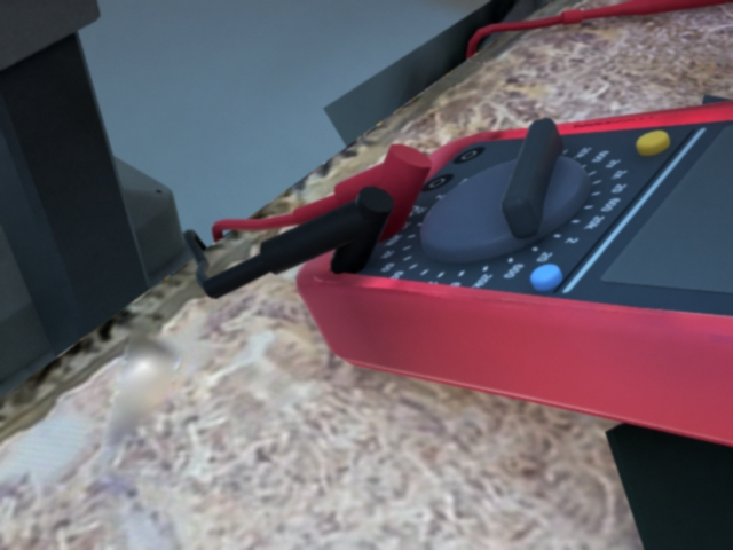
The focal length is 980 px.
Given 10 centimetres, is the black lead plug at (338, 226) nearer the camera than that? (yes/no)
no

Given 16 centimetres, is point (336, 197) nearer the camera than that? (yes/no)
no

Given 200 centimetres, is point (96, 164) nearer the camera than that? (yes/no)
yes

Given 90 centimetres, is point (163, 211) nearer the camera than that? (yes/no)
no

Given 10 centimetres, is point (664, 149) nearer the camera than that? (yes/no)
no

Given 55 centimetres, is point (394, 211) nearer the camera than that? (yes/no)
yes

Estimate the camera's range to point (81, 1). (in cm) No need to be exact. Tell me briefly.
Maybe 104 centimetres.

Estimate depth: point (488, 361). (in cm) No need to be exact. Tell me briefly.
It's about 22 centimetres away.

